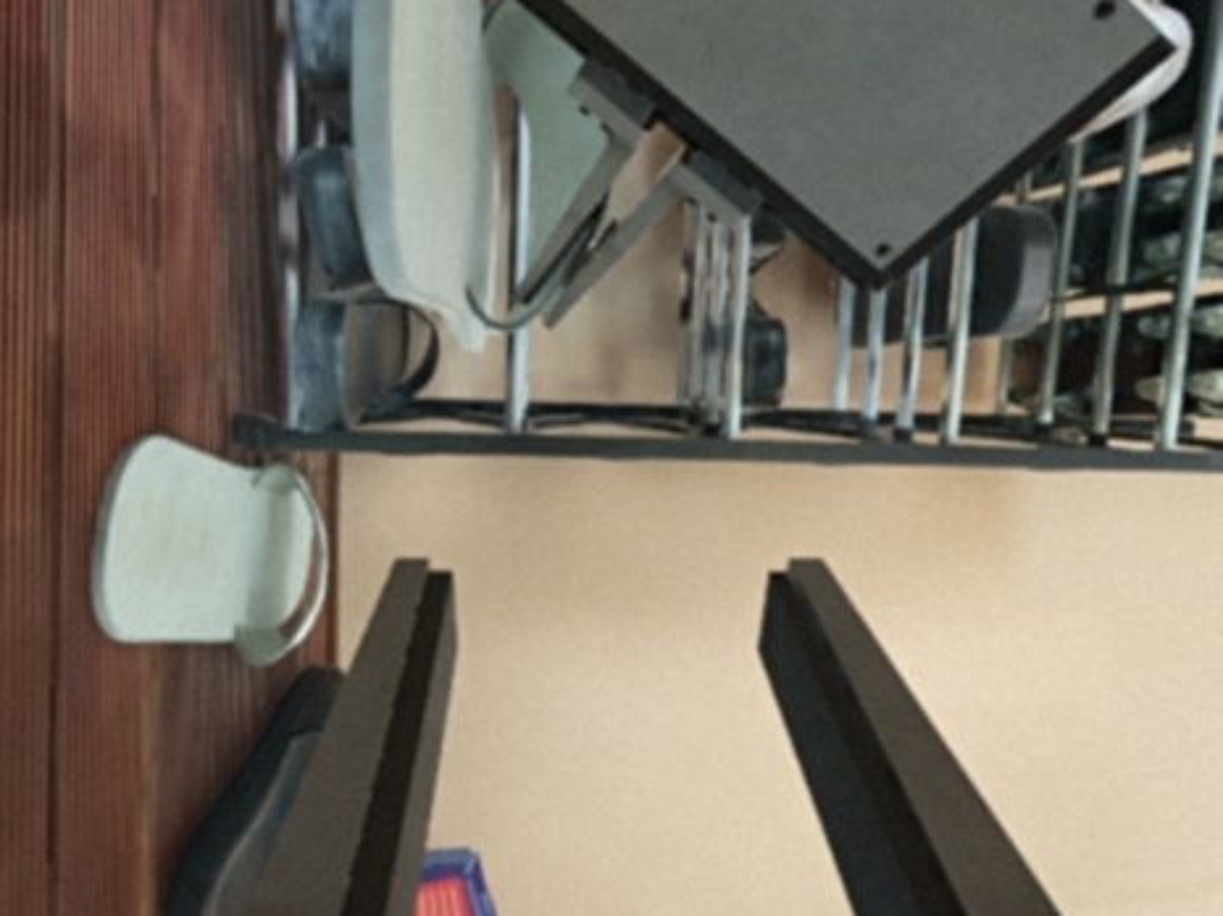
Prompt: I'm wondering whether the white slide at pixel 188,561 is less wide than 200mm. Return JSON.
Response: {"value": true}

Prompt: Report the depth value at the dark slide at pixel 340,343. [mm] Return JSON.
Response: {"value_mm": 449}

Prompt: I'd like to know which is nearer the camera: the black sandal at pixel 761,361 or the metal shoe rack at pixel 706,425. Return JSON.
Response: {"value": "black sandal"}

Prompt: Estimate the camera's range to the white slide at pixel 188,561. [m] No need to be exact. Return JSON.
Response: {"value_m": 0.41}

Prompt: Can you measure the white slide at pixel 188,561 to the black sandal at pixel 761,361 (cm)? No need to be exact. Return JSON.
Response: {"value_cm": 35}

